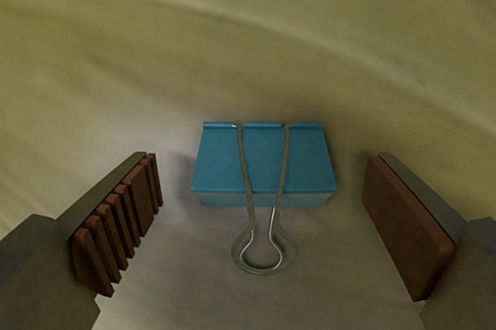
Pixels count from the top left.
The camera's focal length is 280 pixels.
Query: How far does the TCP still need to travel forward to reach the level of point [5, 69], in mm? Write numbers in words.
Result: thirty-seven millimetres
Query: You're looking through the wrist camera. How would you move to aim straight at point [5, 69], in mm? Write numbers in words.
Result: left by one hundred thirty-four millimetres, then up by thirty-four millimetres
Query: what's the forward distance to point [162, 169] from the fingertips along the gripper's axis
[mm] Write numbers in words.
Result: eighteen millimetres
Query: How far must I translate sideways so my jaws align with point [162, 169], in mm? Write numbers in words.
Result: left by thirty-five millimetres
